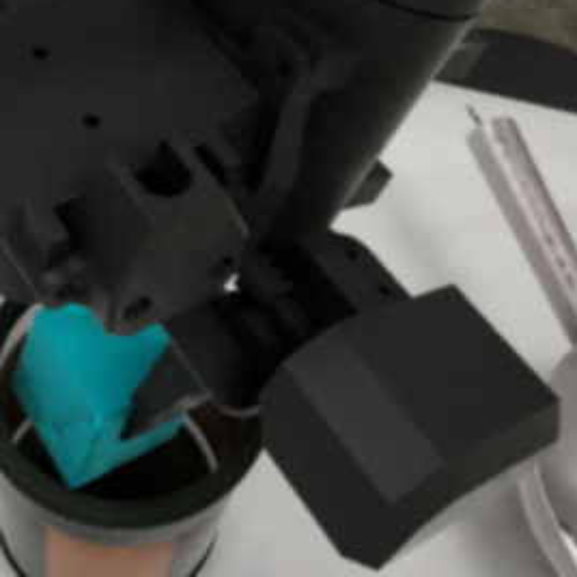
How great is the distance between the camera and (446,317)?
0.750 feet

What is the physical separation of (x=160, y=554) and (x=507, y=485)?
4.94 inches

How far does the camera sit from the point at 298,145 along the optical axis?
0.20m

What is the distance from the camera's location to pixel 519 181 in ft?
1.35

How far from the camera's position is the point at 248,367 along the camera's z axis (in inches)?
9.24

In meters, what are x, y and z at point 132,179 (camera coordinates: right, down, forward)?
(-0.026, -0.018, 0.164)

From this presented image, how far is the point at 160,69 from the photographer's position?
193mm

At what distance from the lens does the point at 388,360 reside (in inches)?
8.21

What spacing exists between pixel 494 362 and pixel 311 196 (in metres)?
0.05

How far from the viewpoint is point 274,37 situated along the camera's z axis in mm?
190

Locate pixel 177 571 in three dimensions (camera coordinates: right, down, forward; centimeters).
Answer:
(-3.7, 9.2, 34.7)

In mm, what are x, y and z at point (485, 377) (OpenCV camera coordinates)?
(40, 18, 220)

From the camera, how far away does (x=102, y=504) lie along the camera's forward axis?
0.924 feet

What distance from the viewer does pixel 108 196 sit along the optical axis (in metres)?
0.17
